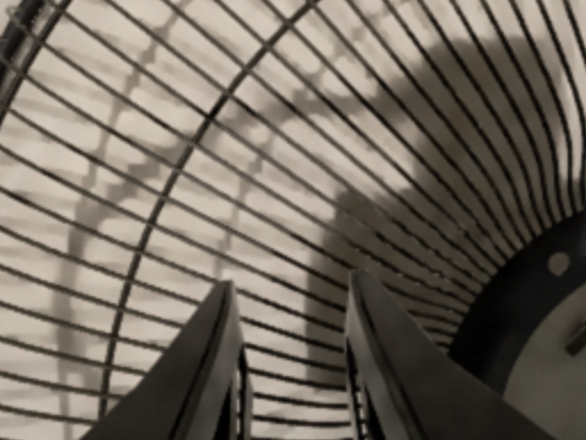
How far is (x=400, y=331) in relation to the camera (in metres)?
0.075

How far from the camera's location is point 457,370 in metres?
0.064

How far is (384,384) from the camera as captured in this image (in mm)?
64

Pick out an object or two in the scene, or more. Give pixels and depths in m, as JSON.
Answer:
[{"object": "black fan cage", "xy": [489, 322], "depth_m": 0.154}]

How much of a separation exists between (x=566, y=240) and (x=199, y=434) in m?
0.128

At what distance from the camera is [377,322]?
0.257 feet

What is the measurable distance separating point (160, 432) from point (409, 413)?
0.088 ft

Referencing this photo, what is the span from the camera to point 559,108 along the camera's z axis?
0.408 ft

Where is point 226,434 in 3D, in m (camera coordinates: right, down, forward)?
(-0.010, 0.035, 0.090)

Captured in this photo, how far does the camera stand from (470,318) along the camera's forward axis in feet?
0.508

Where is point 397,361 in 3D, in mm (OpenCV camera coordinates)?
(14, 18, 68)

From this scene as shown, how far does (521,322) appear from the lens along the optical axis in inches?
6.05

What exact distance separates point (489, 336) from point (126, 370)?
104 mm

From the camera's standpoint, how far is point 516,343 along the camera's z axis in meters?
0.155
